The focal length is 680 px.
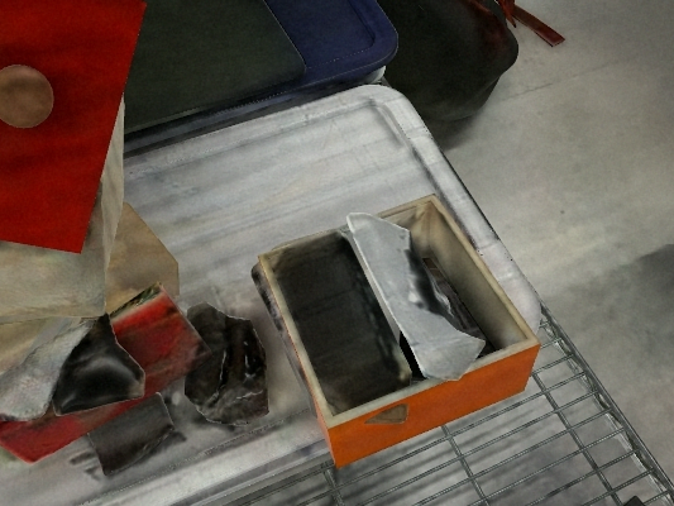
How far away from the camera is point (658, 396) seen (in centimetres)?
77.6

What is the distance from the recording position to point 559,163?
0.97 m

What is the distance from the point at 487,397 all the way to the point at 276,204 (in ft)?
0.73

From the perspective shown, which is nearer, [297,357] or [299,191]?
[297,357]

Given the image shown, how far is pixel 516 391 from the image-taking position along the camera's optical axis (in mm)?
434

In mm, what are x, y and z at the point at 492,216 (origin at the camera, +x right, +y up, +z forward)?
(212, 49, 921)

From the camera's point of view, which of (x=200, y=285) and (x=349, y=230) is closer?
(x=349, y=230)

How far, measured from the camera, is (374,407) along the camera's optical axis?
371 millimetres

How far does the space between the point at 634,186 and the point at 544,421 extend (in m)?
0.39

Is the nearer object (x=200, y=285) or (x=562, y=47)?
(x=200, y=285)

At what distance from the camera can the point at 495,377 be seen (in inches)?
15.81

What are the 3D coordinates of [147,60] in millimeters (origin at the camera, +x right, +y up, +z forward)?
(-161, 164, 573)

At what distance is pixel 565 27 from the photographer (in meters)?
1.15

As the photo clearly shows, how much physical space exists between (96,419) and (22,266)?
5.59 inches

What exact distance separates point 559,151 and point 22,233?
85.4 cm

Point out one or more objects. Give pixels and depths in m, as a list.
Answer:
- orange wooden box (483, 381): 0.399 m
- black rectangular slab (338, 353): 0.397 m

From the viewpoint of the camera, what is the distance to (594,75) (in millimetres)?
1081

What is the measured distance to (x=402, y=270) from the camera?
1.393ft
